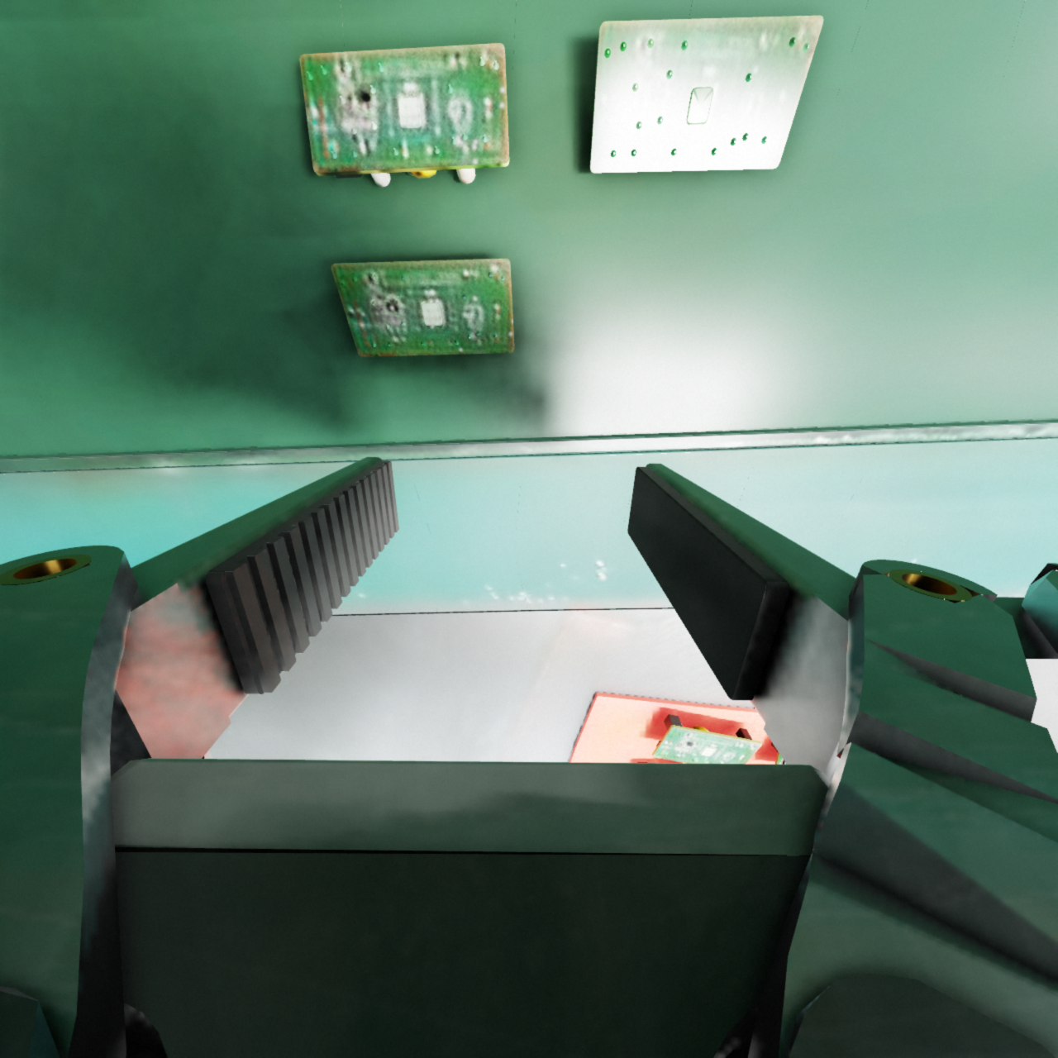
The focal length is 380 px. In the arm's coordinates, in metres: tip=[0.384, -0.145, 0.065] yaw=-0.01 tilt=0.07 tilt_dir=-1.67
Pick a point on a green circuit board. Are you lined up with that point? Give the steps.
Green circuit board: pixel (450, 85)
Spot straight below the gripper: (519, 446)
Error right in the image ≈ -0.021 m
Error up in the image ≈ 0.103 m
Image right, in the arm's axes = (cos(yaw), sin(yaw)) = (cos(-0.01), sin(-0.01)) = (1.000, -0.010)
Image up, in the arm's axes = (-sin(yaw), cos(yaw)) = (0.010, 1.000)
Move = error right × image right + error up × image up = -0.021 × (1.000, -0.010) + 0.103 × (0.010, 1.000) = (-0.020, 0.103) m
Target = tip + move = (0.384, -0.145) + (-0.020, 0.103) = (0.364, -0.042) m
Distance to move = √((-0.020)² + 0.103²) = 0.105 m
Lined up (within 0.02 m)? 0.105 ≥ 0.02, so no
